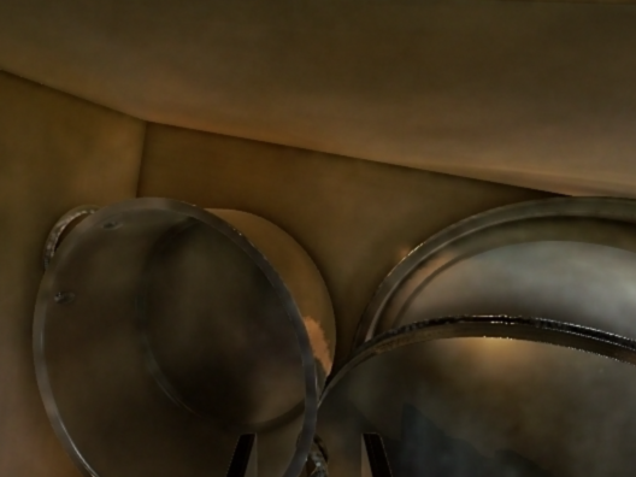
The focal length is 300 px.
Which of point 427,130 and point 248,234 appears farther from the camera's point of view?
point 248,234

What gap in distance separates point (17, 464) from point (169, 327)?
151 mm

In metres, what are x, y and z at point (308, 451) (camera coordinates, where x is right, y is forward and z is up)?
(-0.005, 0.170, -0.116)

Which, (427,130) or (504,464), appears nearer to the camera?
(427,130)

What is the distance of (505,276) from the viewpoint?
20.5cm

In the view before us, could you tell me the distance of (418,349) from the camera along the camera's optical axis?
0.175 m

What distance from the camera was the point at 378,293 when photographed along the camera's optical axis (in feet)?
0.695

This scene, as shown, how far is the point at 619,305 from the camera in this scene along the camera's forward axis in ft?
0.600

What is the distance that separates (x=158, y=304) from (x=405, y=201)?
0.249 m

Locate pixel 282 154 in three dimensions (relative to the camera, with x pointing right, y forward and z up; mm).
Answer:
(-30, 250, 71)

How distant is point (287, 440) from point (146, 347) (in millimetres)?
169

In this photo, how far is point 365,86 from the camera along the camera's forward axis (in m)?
0.086

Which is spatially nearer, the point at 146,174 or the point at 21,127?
the point at 21,127

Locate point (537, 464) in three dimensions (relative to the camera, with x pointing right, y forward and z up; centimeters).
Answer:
(10.0, 14.3, -10.3)

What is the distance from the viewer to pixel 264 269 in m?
0.167

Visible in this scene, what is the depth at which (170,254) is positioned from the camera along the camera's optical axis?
285 millimetres

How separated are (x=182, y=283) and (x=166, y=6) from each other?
257 mm

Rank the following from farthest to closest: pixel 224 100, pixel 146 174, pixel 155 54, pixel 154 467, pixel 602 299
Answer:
pixel 146 174 → pixel 154 467 → pixel 602 299 → pixel 224 100 → pixel 155 54

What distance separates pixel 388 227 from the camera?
232 mm

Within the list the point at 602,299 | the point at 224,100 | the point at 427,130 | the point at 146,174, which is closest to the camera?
the point at 427,130

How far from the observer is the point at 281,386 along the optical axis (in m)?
0.266

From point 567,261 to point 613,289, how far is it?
0.087 feet

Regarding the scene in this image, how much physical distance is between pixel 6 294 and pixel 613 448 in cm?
35.9
